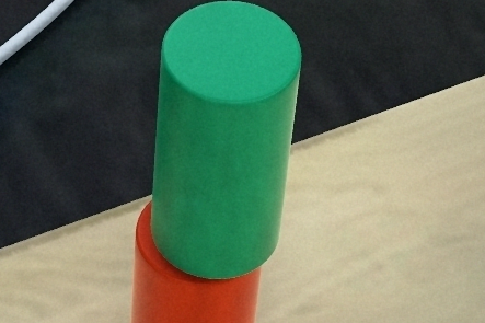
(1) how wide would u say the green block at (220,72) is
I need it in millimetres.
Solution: 29mm.
